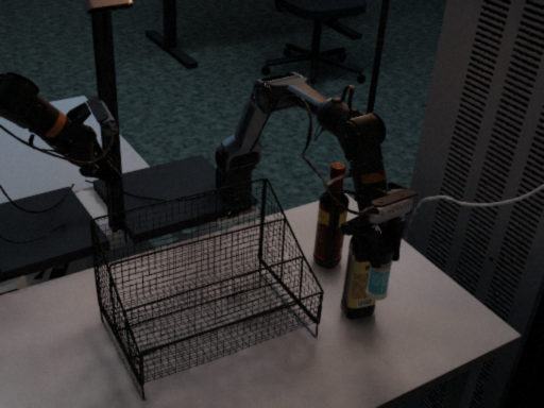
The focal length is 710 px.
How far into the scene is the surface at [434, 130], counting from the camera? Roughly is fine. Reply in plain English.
1.7 m.
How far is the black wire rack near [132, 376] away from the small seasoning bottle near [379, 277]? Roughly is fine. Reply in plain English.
Somewhere around 0.5 m.
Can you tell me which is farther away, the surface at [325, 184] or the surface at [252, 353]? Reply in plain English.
Farther: the surface at [252, 353]
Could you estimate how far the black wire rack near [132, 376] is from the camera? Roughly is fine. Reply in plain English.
1.2 m from the camera.
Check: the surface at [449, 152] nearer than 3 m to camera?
Yes
